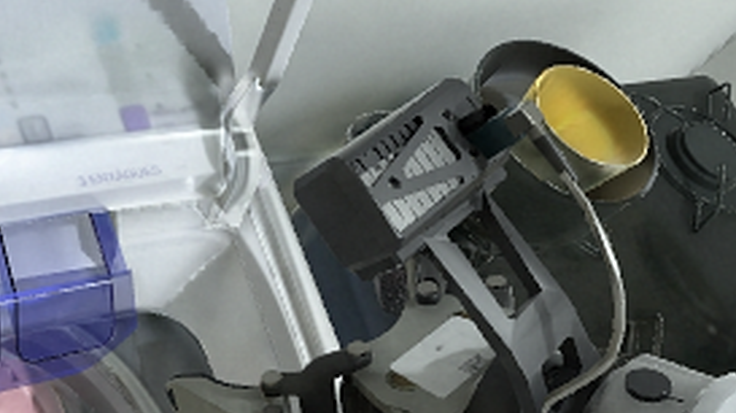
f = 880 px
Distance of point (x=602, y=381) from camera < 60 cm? Yes
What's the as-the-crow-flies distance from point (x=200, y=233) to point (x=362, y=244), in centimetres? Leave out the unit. 36.5
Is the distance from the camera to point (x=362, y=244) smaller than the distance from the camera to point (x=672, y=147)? Yes
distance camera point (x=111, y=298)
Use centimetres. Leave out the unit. 54.7
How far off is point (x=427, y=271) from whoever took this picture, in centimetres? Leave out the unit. 36.9
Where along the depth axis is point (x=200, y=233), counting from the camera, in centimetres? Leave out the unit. 60.8
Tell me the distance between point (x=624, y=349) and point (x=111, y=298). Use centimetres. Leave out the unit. 50.8
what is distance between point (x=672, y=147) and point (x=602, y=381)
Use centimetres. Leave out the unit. 79.9
